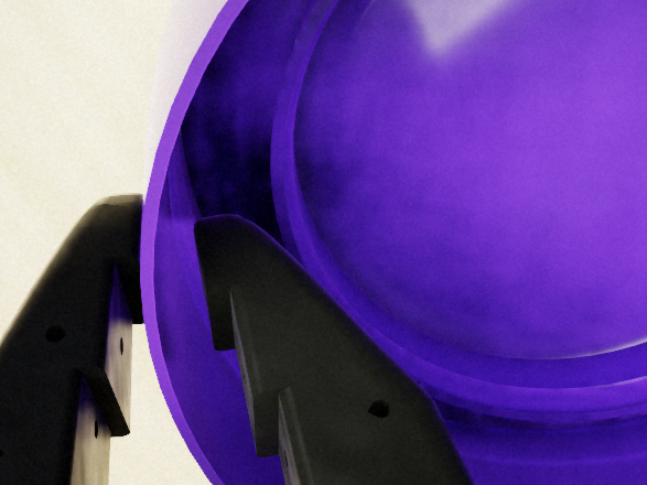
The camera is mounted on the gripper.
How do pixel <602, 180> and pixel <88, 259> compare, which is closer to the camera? pixel <88, 259>
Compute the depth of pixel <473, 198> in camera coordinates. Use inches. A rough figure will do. 4
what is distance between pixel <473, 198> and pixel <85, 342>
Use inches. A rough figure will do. 2
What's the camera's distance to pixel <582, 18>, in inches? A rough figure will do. 3
